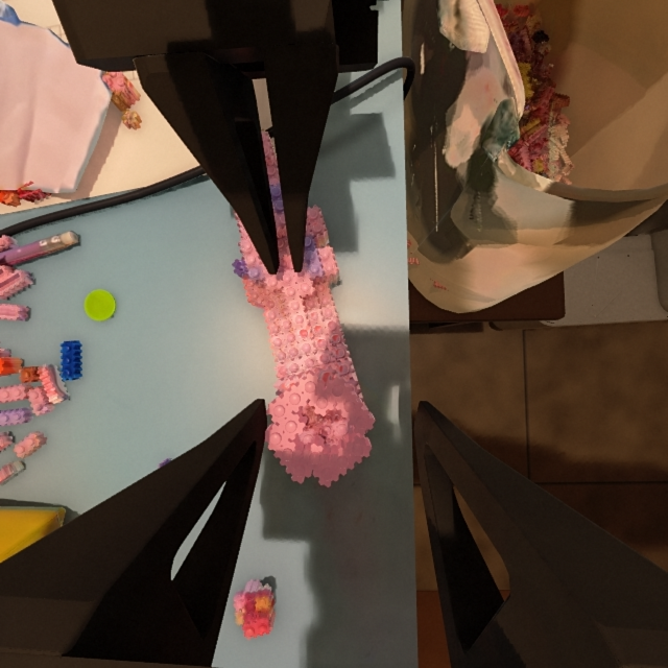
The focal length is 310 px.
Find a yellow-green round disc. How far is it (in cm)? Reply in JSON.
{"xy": [100, 301], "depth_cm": 19.0}
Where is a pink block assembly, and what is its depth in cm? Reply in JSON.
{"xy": [320, 462], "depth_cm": 11.5}
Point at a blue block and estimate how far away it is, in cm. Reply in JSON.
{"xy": [72, 360], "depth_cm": 18.5}
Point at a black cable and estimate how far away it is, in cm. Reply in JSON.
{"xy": [128, 198], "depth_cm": 19.0}
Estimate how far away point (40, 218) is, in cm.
18.9
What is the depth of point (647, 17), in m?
0.270
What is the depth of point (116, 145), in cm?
19.4
